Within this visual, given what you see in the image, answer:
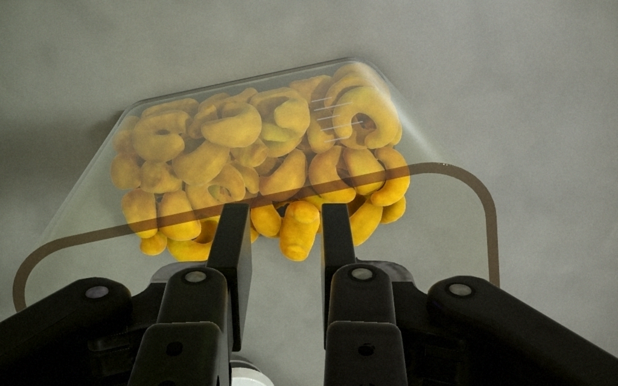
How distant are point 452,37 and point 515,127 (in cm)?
6.8

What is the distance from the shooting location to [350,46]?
320mm

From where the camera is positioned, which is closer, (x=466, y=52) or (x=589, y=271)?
(x=466, y=52)

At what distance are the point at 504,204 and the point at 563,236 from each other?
1.97 inches

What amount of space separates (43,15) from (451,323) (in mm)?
269

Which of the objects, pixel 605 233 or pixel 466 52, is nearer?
pixel 466 52

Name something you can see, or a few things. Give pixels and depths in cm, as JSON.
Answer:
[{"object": "puff", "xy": [298, 225], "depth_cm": 32.5}]

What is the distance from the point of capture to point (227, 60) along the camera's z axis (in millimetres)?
317

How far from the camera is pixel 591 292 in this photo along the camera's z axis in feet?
1.35

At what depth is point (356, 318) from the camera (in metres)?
0.11

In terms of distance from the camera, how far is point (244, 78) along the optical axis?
32.3cm

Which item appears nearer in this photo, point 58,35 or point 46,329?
point 46,329

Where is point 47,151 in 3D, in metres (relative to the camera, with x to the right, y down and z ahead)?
(-0.142, -0.022, 0.331)

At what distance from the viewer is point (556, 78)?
33.9 centimetres

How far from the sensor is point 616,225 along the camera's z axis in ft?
1.27

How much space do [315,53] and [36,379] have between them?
0.24 metres

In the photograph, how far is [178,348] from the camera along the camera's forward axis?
92 mm

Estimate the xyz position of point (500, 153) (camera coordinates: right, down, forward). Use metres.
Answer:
(0.112, -0.023, 0.357)
